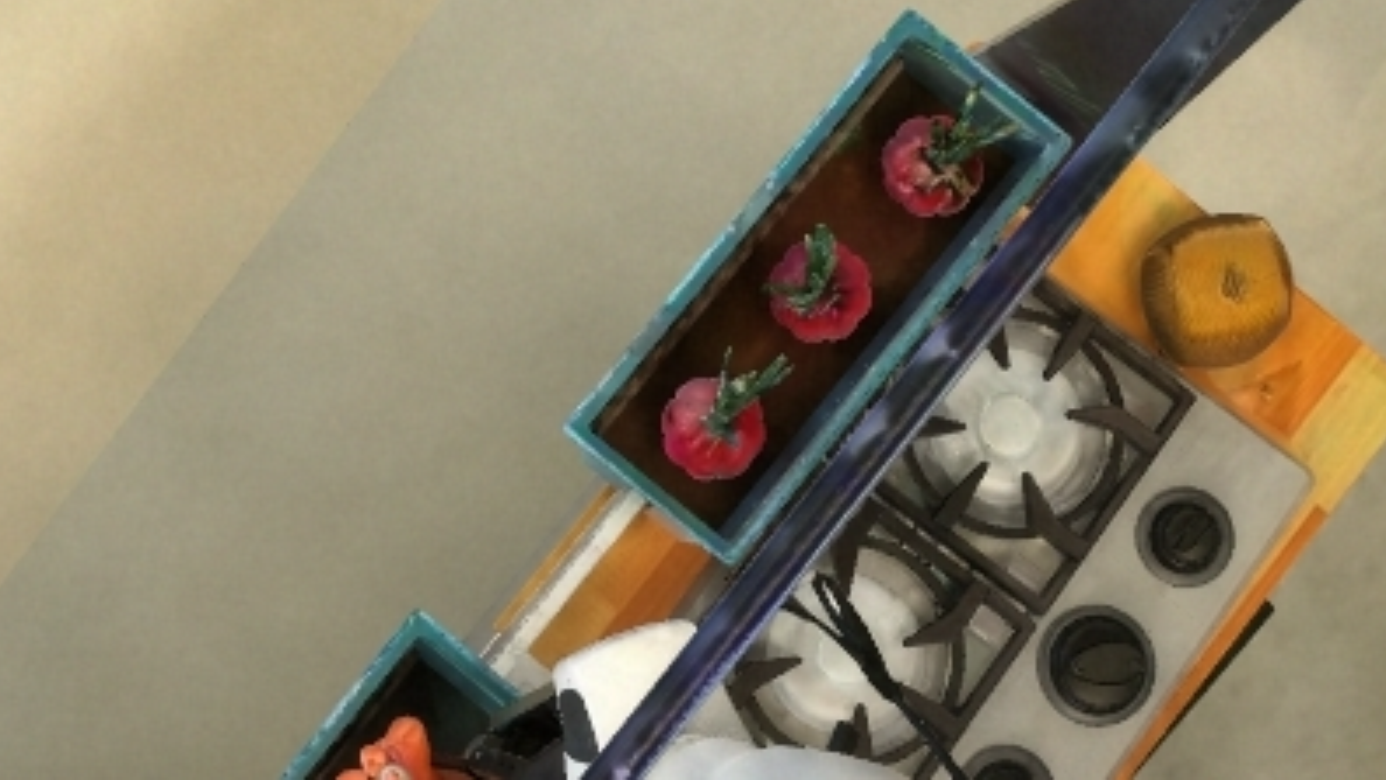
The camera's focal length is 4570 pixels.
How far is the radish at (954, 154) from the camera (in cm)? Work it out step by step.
Real span ≈ 4.1 cm
Opposite edges: (919, 119), (981, 181)
Span in pixels = √((981 - 919)² + (181 - 119)²) = 88 px
Distance = focal length · real span / span in pixels = 4570 · 4.1 / 88 = 212.9 cm
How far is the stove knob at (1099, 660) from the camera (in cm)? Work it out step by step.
Real span ≈ 4.9 cm
Opposite edges: (1099, 616), (1099, 716)
Span in pixels = 716 - 616 = 100 px
Distance = focal length · real span / span in pixels = 4570 · 4.9 / 100 = 223.9 cm
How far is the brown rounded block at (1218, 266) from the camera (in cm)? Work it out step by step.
Real span ≈ 7.6 cm
Opposite edges: (1218, 213), (1218, 366)
Span in pixels = 366 - 213 = 153 px
Distance = focal length · real span / span in pixels = 4570 · 7.6 / 153 = 227.0 cm
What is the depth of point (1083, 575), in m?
2.268
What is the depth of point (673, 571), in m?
2.259
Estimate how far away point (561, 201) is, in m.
2.877
